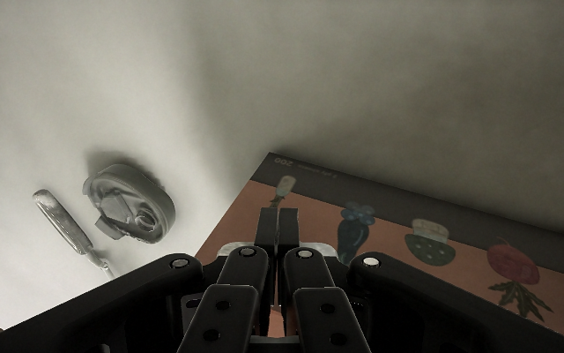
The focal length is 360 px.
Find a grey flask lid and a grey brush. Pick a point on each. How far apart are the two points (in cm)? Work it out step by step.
Grey flask lid: at (111, 188), depth ≈ 33.5 cm
Grey brush: at (49, 205), depth ≈ 39.4 cm
Offset across the image ≈ 9.8 cm
Depth offset = 39.4 − 33.5 = 5.9 cm
Straight-line distance = √(offset across the image² + depth offset²) = √(9.8² + 5.9²) = 11.4 cm
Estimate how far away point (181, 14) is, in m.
0.229
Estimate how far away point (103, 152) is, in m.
0.332
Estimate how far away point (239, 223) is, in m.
0.205
